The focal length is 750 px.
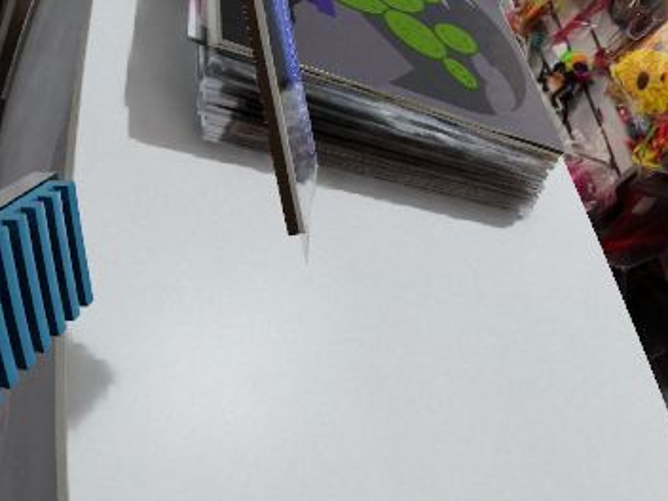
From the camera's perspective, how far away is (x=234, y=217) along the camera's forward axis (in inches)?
17.78

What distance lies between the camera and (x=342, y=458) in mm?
395

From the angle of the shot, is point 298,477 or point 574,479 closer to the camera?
point 298,477

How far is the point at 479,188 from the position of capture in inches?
22.42

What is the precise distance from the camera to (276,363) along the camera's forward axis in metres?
0.41

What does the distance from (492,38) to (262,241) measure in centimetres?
29.4

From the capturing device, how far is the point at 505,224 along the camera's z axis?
1.946 feet

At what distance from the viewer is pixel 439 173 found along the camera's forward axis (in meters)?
0.54

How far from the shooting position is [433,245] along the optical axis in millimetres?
533

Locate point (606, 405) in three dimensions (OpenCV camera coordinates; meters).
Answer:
(0.200, 0.119, 0.530)

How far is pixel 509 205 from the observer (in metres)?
0.60

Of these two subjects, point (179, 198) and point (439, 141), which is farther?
point (439, 141)

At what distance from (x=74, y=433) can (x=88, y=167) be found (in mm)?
156

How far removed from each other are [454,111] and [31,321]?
1.502 ft

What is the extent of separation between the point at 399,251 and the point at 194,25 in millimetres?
201

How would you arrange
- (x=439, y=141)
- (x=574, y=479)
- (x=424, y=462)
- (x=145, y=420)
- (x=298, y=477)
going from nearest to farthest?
(x=145, y=420) → (x=298, y=477) → (x=424, y=462) → (x=574, y=479) → (x=439, y=141)

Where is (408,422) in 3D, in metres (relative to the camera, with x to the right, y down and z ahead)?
(0.042, 0.101, 0.432)

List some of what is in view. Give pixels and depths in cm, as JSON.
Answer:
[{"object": "blue jellyfish plaque", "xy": [291, 194], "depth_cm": 13.2}]
